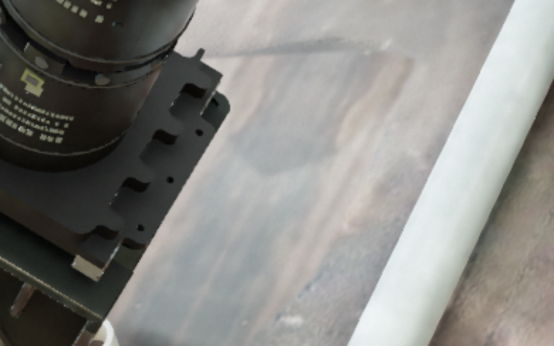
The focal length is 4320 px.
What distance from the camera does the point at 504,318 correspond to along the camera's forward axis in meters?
1.309

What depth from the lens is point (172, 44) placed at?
1207mm

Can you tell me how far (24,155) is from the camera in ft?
4.015

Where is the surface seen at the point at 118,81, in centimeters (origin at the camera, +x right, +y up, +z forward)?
(-4.4, 2.5, 119.5)

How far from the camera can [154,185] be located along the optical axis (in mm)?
1247

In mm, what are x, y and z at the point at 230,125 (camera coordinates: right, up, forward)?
(-15, 15, 1396)

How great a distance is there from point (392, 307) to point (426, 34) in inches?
5.70

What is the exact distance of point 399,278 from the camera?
4.259 feet

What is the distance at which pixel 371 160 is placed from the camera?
4.495ft

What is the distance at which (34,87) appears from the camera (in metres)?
1.196

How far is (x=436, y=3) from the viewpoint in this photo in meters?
1.417

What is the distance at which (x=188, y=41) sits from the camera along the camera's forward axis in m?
1.429

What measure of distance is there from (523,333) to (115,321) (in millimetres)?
131

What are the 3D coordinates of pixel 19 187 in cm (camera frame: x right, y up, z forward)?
(-7.3, -0.4, 122.5)
